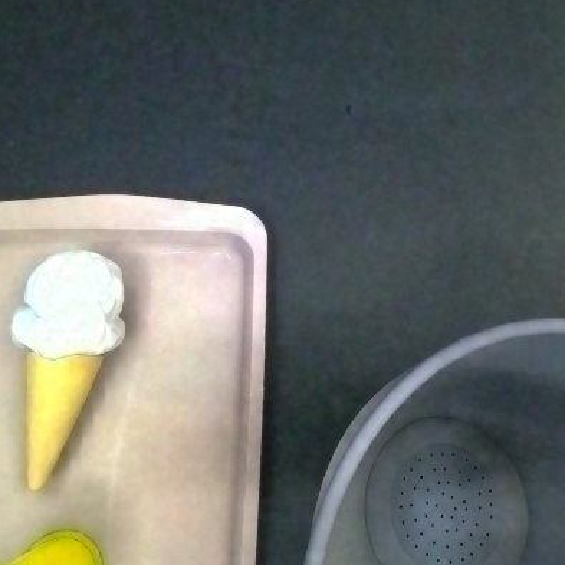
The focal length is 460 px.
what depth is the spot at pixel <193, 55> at around 257 mm
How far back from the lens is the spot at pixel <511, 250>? around 224 mm
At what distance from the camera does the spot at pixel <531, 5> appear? around 257 mm
